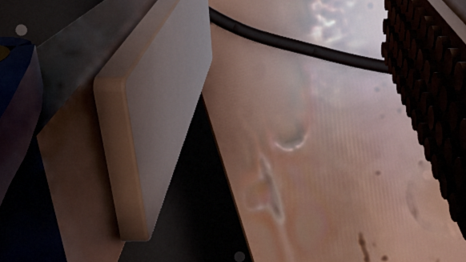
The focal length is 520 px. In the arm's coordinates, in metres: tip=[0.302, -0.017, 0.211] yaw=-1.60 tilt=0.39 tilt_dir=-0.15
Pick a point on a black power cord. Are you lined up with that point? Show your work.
Black power cord: at (232, 24)
Spot straight below the gripper: (276, 36)
Offset right in the picture: about -0.022 m
Offset up in the picture: about 0.006 m
Picture right, in the arm's axes = (cos(yaw), sin(yaw)) = (cos(-1.60), sin(-1.60)) = (-0.029, -1.000)
Picture up, in the arm's axes = (-sin(yaw), cos(yaw)) = (1.000, -0.029)
Move = offset right * picture right + offset up * picture up = -0.022 * (-0.029, -1.000) + 0.006 * (1.000, -0.029) = (0.007, 0.022) m
Goal = tip + move = (0.302, -0.017) + (0.007, 0.022) = (0.309, 0.005) m
Length of the move = sqrt(0.007^2 + 0.022^2) = 0.023 m
Lined up (within 0.02 m)? 0.023 >= 0.02, so no
